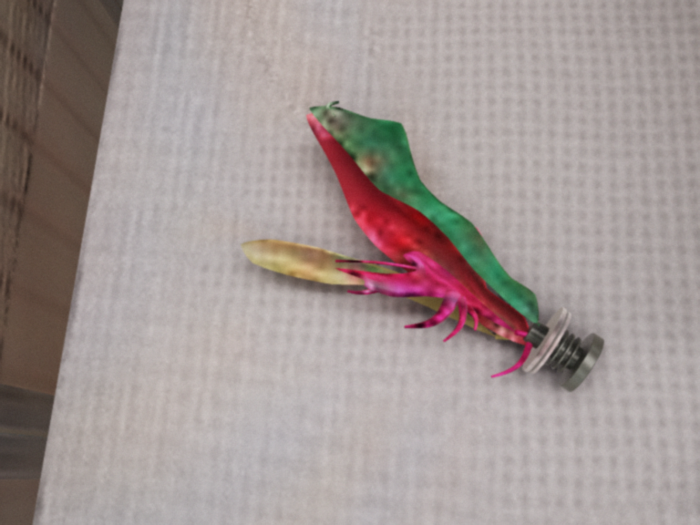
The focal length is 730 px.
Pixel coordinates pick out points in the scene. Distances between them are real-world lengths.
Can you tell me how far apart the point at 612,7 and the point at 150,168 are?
25.7 centimetres

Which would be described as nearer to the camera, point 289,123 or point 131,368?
point 131,368

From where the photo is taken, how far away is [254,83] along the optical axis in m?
0.39

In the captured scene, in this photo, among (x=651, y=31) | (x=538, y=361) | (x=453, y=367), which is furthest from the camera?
(x=651, y=31)

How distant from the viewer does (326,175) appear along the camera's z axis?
14.65 inches

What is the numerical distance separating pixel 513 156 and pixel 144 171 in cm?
19.0

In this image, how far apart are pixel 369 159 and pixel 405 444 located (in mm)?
130

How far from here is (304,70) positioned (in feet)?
1.28

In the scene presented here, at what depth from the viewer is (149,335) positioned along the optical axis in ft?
1.17

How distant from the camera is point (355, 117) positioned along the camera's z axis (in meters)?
0.31

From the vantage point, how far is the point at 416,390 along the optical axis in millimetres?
339

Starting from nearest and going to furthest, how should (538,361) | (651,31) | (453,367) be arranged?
(538,361) < (453,367) < (651,31)

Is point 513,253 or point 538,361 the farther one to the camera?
point 513,253

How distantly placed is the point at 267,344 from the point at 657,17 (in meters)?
0.26

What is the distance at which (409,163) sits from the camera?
0.31 metres

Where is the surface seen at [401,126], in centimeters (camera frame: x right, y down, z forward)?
(2.2, -5.9, 31.4)

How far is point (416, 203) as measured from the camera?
0.31 m

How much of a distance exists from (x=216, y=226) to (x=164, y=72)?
0.313 ft

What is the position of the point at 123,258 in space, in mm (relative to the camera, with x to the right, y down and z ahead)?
(-115, -2, 369)

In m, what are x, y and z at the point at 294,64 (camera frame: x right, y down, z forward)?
(-0.030, -0.106, 0.391)

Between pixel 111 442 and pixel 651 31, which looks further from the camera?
pixel 651 31

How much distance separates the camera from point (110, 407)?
1.144 feet

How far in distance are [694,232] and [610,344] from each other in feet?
0.23
